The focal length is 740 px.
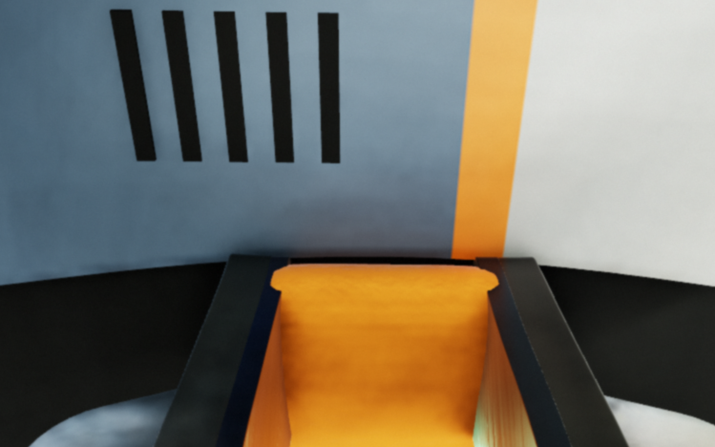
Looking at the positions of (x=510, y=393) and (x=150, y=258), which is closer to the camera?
(x=510, y=393)

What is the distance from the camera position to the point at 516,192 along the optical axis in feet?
0.27

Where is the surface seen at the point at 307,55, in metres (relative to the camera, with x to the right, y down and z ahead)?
(-0.005, -0.017, 0.074)

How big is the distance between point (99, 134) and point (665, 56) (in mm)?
59

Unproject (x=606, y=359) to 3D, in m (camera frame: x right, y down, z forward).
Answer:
(0.034, 0.018, 0.098)

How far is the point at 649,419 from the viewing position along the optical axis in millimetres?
64

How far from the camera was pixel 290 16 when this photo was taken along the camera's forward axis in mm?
72

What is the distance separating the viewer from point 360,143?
0.08 meters

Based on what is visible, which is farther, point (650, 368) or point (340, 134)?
point (650, 368)

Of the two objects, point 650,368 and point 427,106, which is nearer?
point 427,106

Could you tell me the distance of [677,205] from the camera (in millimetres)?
83

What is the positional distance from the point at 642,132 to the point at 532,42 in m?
0.02

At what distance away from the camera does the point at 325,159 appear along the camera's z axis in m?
0.08

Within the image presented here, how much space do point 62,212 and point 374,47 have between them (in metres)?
0.04

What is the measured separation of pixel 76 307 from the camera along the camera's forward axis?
0.10 meters

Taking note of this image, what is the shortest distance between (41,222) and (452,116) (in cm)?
4.9

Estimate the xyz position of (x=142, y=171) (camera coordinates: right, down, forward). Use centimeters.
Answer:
(-2.4, -0.6, 8.2)

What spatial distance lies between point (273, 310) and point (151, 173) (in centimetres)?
2.1

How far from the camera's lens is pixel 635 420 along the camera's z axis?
0.06m

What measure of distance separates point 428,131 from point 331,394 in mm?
31

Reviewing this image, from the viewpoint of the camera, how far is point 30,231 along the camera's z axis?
88mm
